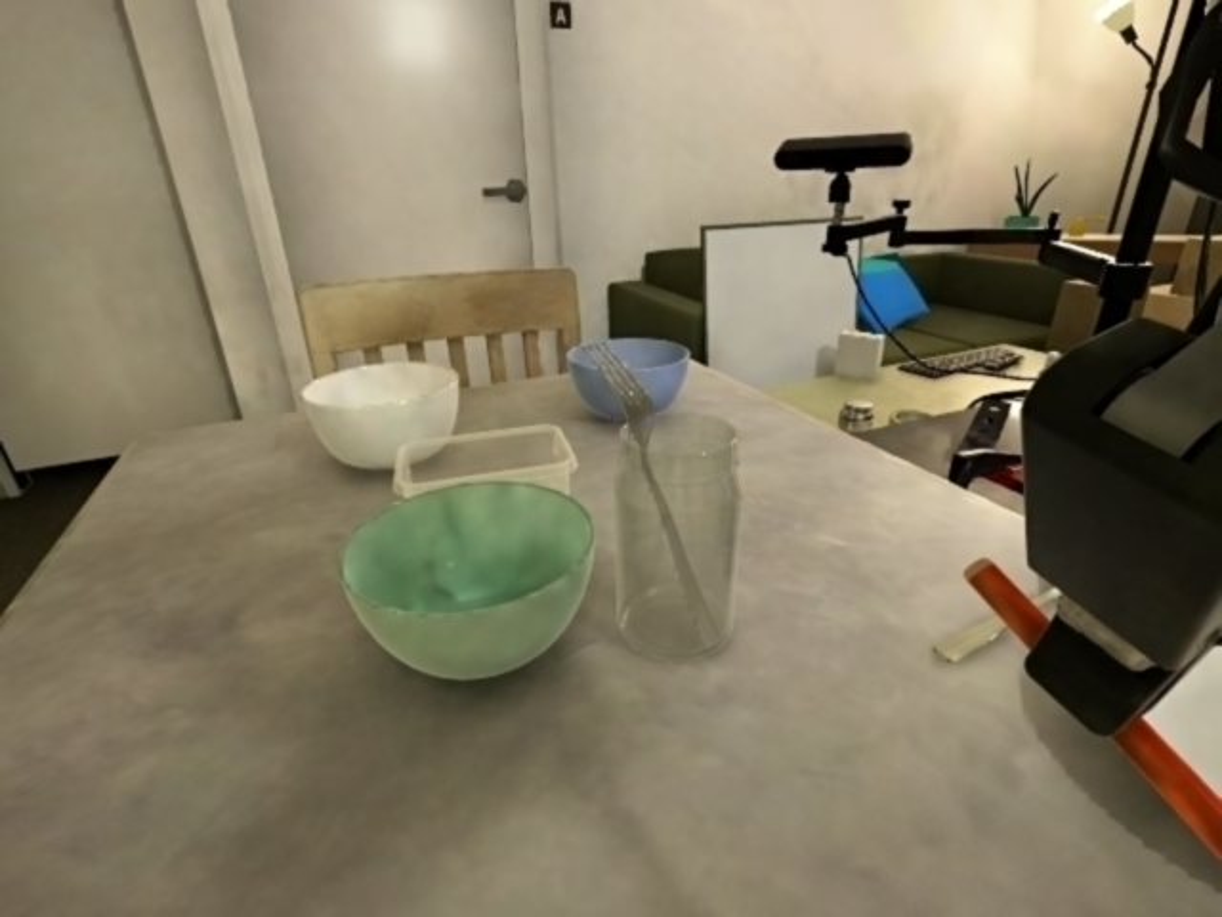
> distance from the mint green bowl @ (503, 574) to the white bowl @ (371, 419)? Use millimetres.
The straight-line distance between the mint green bowl @ (503, 574) and the white bowl @ (371, 419) is 239 mm.
